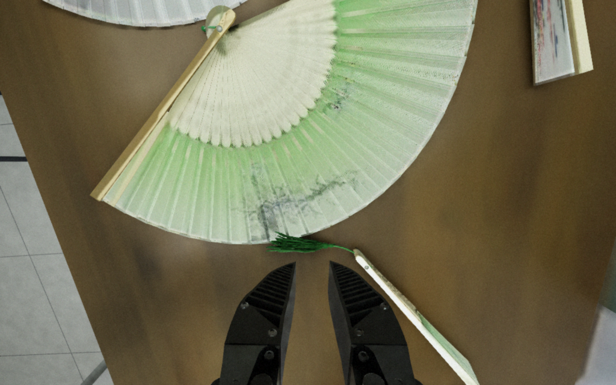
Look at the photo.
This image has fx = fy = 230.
sensor-to-green folding fan located at 308,147 distance (m): 0.21
farther from lens, the surface at 118,328 or the white folding fan located at 557,43: surface at 118,328
range the surface at 513,73 to the surface at 118,328 (m): 0.51
camera-to-surface at 513,73 distance (m): 0.20
nearer of the surface at 156,299 and the surface at 30,295: surface at 156,299
